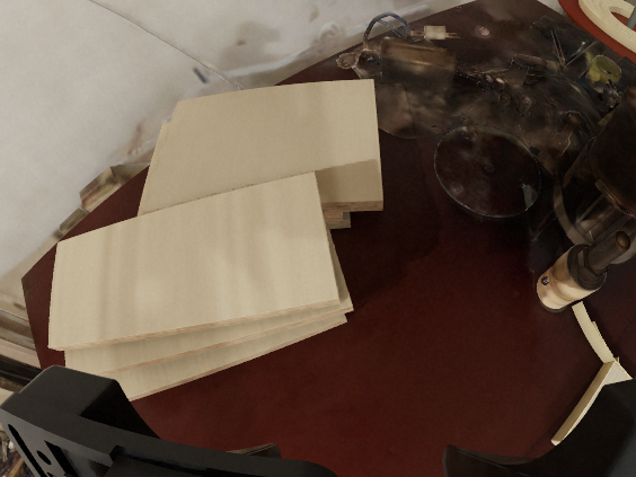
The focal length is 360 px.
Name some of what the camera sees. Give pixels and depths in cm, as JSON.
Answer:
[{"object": "cream cylinder", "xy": [590, 267], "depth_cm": 24.7}, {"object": "cream plank", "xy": [121, 267], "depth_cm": 28.1}]

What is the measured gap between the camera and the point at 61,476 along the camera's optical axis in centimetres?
4.0

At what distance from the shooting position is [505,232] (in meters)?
0.37

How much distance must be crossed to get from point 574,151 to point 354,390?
40.9cm

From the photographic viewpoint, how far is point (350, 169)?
36.0 centimetres

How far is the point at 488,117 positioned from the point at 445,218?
0.591ft

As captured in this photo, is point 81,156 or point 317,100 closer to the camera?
point 317,100

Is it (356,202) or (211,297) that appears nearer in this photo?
(211,297)

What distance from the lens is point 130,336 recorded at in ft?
0.83

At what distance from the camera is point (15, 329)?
95.6 cm

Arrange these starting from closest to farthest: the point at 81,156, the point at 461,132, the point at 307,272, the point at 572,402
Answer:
the point at 307,272 → the point at 572,402 → the point at 461,132 → the point at 81,156

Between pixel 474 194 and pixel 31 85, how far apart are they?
2.755 ft

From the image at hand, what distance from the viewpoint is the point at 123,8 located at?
0.55 metres

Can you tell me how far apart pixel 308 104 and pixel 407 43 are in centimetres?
18.2

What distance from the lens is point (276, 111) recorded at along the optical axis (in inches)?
16.24

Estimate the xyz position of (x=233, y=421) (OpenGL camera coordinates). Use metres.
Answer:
(-0.090, -0.185, -0.324)

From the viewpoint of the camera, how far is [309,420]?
31.6 centimetres

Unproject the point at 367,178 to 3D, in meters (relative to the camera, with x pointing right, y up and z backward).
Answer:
(0.049, 0.060, -0.353)
